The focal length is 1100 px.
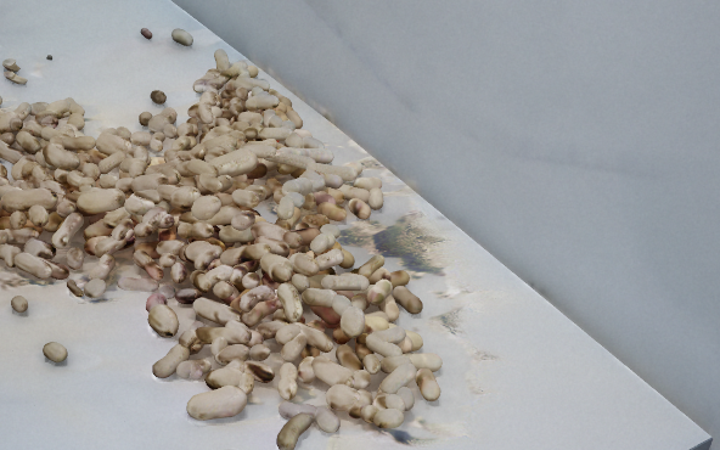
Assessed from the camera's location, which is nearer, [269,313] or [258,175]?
[269,313]

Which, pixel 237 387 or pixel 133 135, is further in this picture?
pixel 133 135

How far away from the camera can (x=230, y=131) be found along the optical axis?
1.006m

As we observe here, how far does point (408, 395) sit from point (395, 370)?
0.072ft

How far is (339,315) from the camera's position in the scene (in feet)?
2.556

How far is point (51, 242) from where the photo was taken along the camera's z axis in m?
0.808

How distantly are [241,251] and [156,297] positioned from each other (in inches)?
2.75

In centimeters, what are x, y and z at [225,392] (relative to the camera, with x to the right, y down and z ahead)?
(-8.6, 10.7, 70.4)

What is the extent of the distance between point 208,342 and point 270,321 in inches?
1.82

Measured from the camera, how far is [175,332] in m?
0.766

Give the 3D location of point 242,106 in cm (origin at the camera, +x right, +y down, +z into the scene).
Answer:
(-11.6, -11.7, 108.1)

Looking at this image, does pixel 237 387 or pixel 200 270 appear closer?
pixel 237 387

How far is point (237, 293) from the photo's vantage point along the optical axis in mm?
810

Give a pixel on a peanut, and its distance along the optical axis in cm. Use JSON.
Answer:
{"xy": [61, 237], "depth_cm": 80.5}

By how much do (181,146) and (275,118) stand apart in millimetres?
97

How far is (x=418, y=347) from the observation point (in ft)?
2.626

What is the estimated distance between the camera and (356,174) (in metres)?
0.976

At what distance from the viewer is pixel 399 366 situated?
0.748 meters
